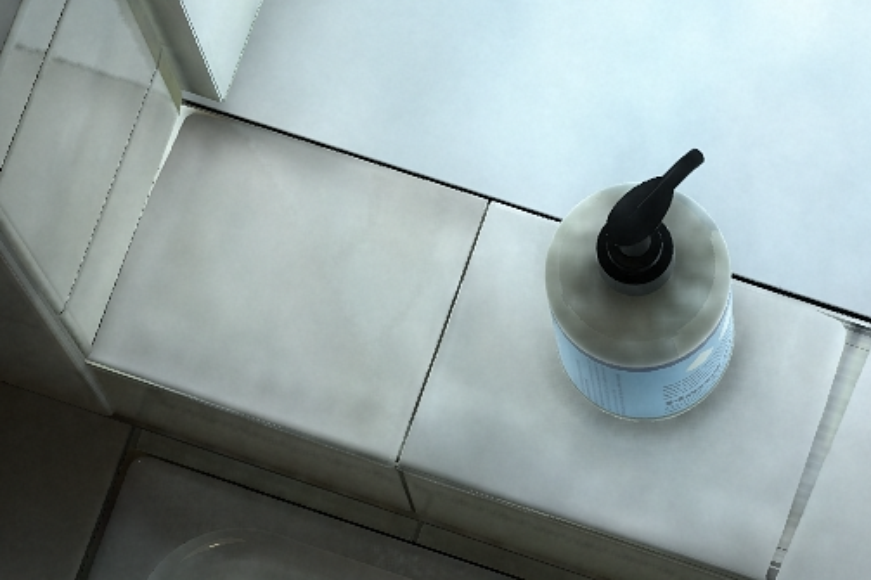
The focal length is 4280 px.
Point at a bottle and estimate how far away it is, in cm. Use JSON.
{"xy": [662, 350], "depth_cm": 150.7}
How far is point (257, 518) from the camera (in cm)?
170.7
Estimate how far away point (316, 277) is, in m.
1.641
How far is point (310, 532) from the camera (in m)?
1.705
